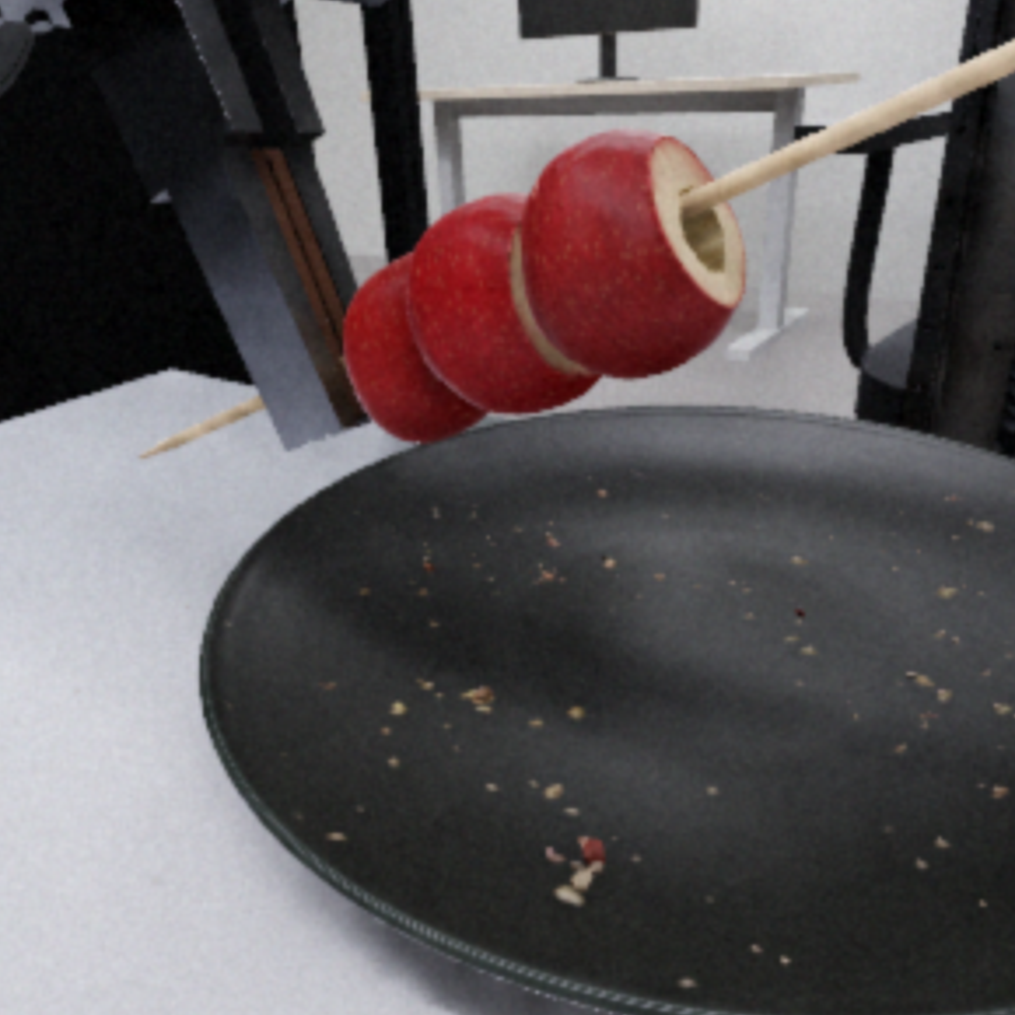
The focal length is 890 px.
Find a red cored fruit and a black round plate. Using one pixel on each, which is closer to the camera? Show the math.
Red cored fruit: pixel (624, 222), depth ≈ 10.1 cm
Black round plate: pixel (855, 729), depth ≈ 16.5 cm
Depths: 10.1 < 16.5
Closer: red cored fruit
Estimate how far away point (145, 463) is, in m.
0.322
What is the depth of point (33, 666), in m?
0.209
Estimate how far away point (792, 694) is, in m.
0.175
